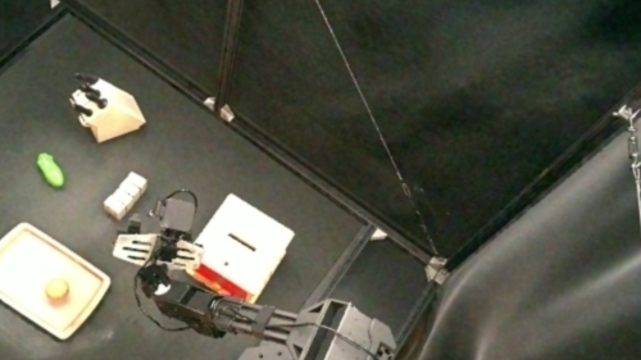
What's the range from the camera to the green toy vegetable at [57, 178]? Report lengths in meters. approx. 1.4 metres
Out of the point at [522, 326] and the pale tray at [12, 277], which one is the farther away? the pale tray at [12, 277]
Which is farther out, the point at [314, 355] or the wooden knife block at [122, 119]? the wooden knife block at [122, 119]
Give an estimate of the distance between the pale tray at [12, 277] and the wooden knife block at [122, 119]. Report lengths in meters. approx. 0.4 metres
In this photo, does the point at [32, 267] lie less than 2 metres from the point the shot was taken from? yes
